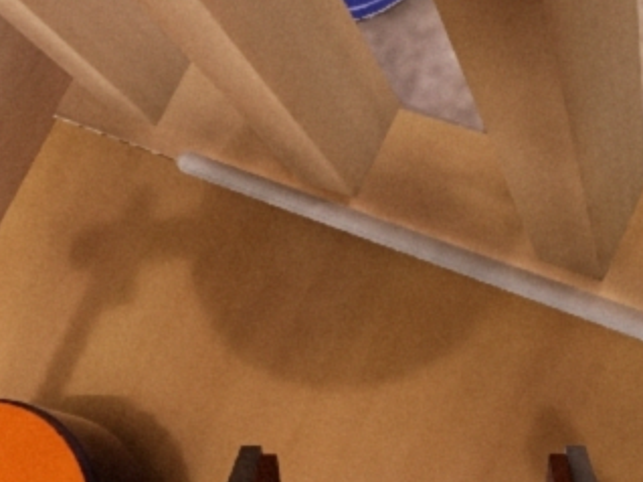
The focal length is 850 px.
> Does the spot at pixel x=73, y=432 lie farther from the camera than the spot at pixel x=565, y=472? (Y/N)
Y
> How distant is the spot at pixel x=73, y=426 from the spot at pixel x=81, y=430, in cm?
0.3 cm
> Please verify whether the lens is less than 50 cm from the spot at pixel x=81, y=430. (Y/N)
Y
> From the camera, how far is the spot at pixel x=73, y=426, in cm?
30.2 cm
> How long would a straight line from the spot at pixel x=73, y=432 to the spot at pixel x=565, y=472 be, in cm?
19.9 cm
